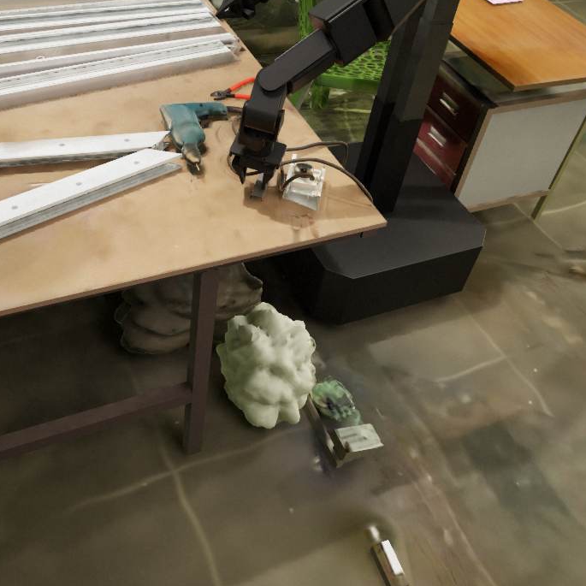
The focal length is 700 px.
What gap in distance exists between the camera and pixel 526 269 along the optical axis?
8.392ft

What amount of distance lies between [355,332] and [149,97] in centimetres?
98.4

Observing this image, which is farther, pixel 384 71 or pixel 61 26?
pixel 384 71

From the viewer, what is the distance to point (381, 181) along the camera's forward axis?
2137 mm

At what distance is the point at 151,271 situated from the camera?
49.33 inches

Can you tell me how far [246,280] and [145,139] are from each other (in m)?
0.643

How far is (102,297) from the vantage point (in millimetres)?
2163

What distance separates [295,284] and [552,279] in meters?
0.988

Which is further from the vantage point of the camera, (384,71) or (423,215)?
(423,215)

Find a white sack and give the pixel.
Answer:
(263, 367)

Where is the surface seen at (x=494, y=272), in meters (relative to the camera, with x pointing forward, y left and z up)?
(2.521, -0.728, 0.074)

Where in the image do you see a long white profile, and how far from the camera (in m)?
(59, 81), 1.568 m

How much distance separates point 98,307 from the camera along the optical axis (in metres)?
2.133

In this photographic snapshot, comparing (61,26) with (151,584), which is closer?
(151,584)

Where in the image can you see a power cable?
(358, 183)

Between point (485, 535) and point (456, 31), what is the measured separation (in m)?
1.508

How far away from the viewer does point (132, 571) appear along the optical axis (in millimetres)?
1607

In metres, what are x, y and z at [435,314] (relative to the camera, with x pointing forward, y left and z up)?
(2.328, -0.475, -0.072)

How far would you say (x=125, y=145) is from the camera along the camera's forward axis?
144.4 cm

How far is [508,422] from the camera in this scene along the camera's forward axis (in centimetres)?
206.4
